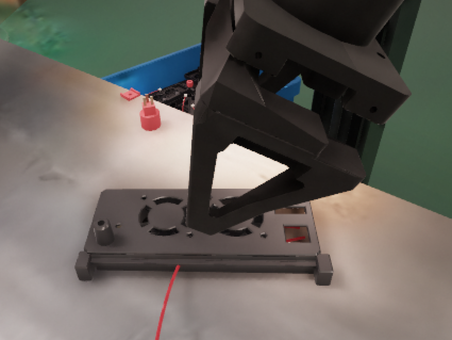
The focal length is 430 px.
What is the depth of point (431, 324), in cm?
21.9
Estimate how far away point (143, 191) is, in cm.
28.9
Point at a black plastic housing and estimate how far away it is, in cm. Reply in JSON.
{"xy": [184, 245], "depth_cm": 25.1}
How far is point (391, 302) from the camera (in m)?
0.23
